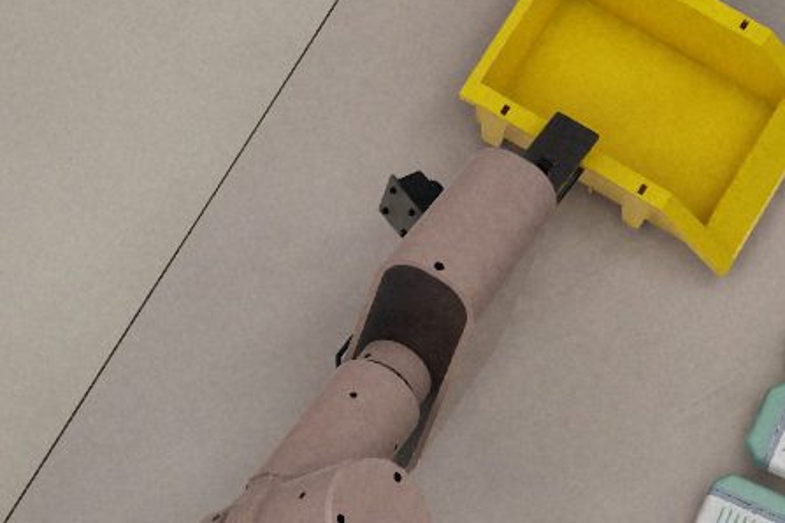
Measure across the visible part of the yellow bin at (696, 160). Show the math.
True size ≈ 17.2 cm
Opposite edges: (509, 16), (784, 176)
Apparent size = √((784 − 509)² + (176 − 16)²) = 318 px
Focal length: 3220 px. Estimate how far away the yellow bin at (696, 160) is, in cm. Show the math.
Distance from the camera = focal length × true size / apparent size = 3220 × 17.2 / 318 = 174.2 cm
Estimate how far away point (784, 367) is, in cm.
172.4
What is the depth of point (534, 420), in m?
1.708
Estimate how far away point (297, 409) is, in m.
1.704
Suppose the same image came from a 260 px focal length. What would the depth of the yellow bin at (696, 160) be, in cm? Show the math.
Distance from the camera = focal length × true size / apparent size = 260 × 17.2 / 318 = 14.1 cm
